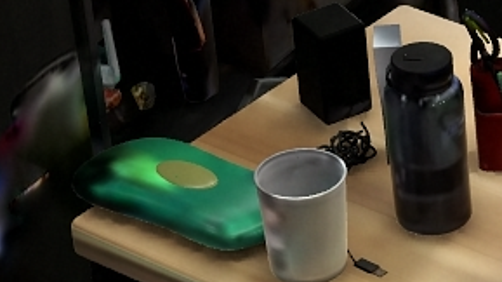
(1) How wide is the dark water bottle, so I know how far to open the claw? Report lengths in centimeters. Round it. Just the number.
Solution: 9
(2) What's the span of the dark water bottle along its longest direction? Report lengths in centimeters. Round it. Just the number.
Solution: 22
